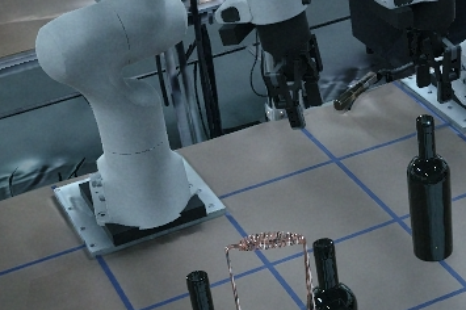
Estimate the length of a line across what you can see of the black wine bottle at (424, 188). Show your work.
Real size ~ 7.0 cm
Edge pixels: (407, 190), (451, 186)
Size in the image = sqrt((451 - 407)**2 + (190 - 186)**2) = 44 px
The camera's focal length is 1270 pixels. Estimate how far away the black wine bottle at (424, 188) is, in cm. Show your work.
Distance from the camera = focal length * real size / size in the image = 1270 * 7.0 / 44 = 202.0 cm
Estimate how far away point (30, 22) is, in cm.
305.9
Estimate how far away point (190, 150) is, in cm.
246.4
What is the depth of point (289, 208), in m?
2.258
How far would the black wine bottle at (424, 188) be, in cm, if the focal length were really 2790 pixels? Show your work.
Distance from the camera = focal length * real size / size in the image = 2790 * 7.0 / 44 = 443.9 cm
